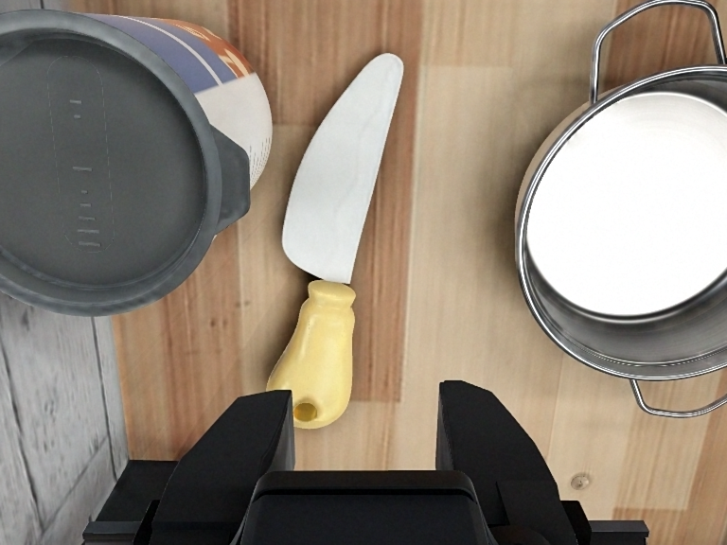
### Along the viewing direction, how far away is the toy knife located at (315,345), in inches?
Somewhere near 8.5 inches.

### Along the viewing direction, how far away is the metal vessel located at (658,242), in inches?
Somewhere near 8.5 inches.

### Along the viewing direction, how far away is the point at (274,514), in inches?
Somewhere near 2.9 inches.

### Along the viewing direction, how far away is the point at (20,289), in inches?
Somewhere near 5.5 inches.

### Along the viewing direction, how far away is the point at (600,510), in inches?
Somewhere near 10.2 inches.

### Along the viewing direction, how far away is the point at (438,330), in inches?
Somewhere near 9.1 inches.

